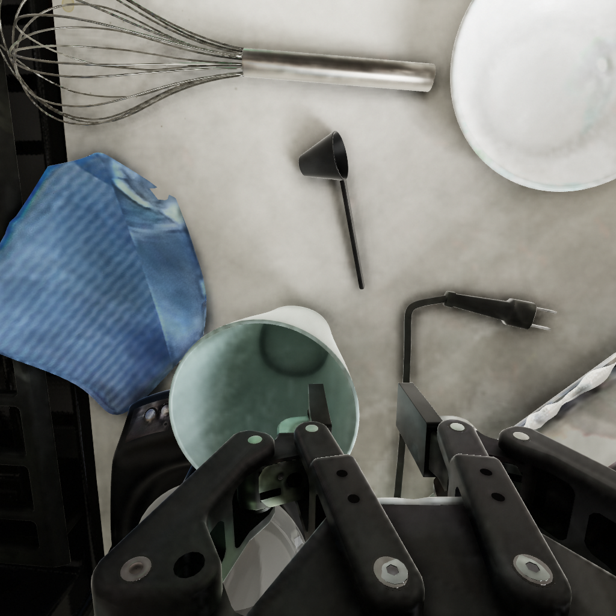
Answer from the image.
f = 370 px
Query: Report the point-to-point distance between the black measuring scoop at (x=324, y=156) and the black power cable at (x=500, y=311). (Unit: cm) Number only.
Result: 16.3
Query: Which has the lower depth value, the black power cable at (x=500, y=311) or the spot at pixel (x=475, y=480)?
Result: spot at pixel (x=475, y=480)
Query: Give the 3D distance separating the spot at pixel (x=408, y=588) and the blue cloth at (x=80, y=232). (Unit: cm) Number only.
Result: 28.9
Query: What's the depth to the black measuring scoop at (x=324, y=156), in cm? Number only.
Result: 23.9
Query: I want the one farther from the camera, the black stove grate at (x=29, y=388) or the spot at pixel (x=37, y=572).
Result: spot at pixel (x=37, y=572)
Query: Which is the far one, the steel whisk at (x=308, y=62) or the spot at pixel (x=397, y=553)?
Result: steel whisk at (x=308, y=62)
